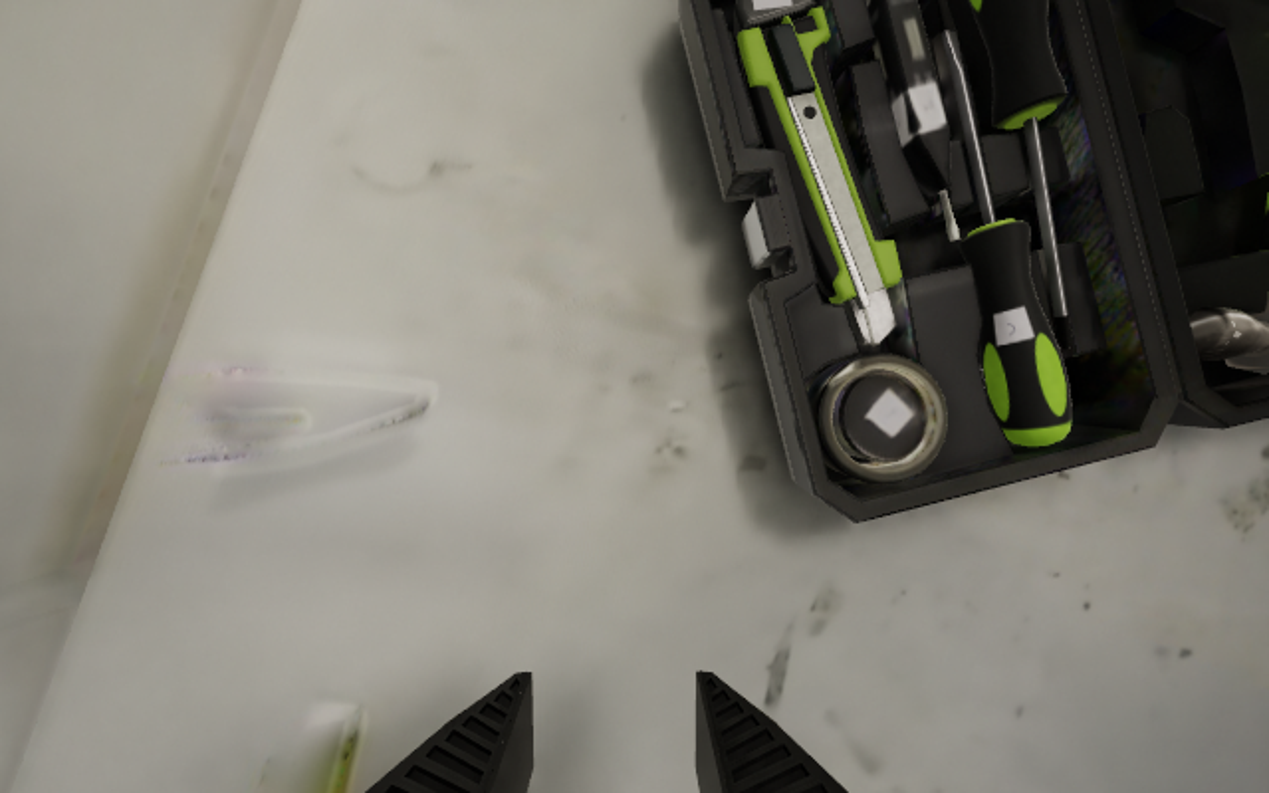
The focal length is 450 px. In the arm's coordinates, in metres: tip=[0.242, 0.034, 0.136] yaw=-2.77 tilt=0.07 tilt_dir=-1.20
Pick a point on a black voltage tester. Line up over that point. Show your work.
Black voltage tester: at (891, 38)
Spot straight below the gripper: (623, 578)
Gap right in the image ≈ 0.109 m
Gap up in the image ≈ 0.233 m
Image right, in the arm's axes = (cos(yaw), sin(yaw)) = (cos(-2.77), sin(-2.77)) = (-0.932, -0.363)
Image up, in the arm's axes = (-sin(yaw), cos(yaw)) = (0.363, -0.932)
Move = gap right · image right + gap up · image up = 0.109 · (-0.932, -0.363) + 0.233 · (0.363, -0.932) = (-0.017, -0.257) m
Goal = tip + move = (0.242, 0.034) + (-0.017, -0.257) = (0.225, -0.223) m
Distance to move = √((-0.017)² + (-0.257)²) = 0.258 m
Lined up to begin with (within 0.02 m)? 0.258 ≥ 0.02, so no
